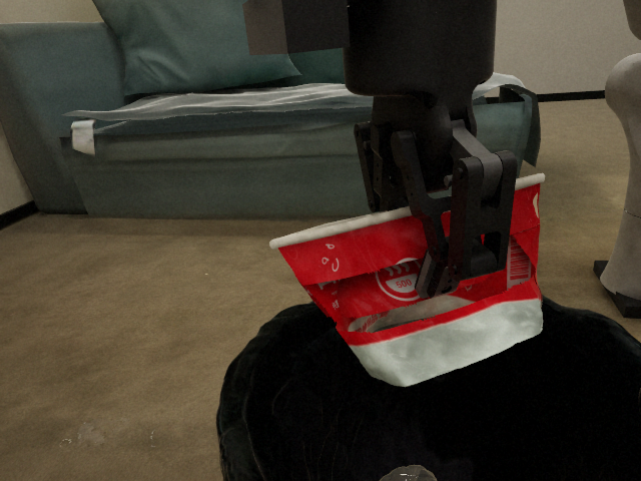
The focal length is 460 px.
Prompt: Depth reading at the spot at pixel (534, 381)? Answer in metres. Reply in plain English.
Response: I'd estimate 0.37 metres.

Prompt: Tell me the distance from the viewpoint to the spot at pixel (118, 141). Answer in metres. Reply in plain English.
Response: Its depth is about 1.33 metres.

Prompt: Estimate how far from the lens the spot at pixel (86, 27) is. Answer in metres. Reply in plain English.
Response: Close to 1.60 metres.

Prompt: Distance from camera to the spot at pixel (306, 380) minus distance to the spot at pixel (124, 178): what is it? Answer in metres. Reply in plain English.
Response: Looks like -1.01 metres.

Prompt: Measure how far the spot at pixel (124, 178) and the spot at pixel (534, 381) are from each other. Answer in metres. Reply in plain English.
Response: approx 1.30 metres

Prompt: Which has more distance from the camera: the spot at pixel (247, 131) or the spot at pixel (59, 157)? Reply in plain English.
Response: My answer is the spot at pixel (59, 157).

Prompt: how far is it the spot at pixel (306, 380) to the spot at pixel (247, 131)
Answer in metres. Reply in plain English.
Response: Roughly 0.96 metres in a straight line.

